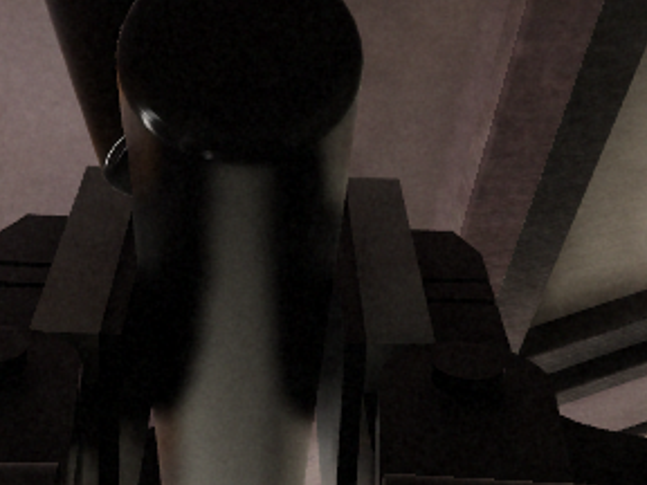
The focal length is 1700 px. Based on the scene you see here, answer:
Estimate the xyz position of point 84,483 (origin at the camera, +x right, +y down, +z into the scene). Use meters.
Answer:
(-0.016, 0.017, 0.119)

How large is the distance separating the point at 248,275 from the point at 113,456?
0.80 inches

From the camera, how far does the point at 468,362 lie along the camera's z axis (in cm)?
11.6

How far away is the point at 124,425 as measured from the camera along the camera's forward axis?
0.129 metres

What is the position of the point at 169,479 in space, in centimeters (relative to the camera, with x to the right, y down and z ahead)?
(-1.5, 2.3, 16.8)

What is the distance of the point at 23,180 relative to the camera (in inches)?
7.00

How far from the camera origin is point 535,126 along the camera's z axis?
20.3cm

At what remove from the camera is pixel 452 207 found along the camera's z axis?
0.225 metres

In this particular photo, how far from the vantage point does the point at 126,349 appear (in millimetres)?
128

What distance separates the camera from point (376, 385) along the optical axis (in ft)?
0.409

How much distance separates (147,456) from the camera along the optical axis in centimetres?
25.7

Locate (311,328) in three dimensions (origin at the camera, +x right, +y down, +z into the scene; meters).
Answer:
(-0.001, 0.007, 0.131)

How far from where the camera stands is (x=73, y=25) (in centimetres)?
11.4
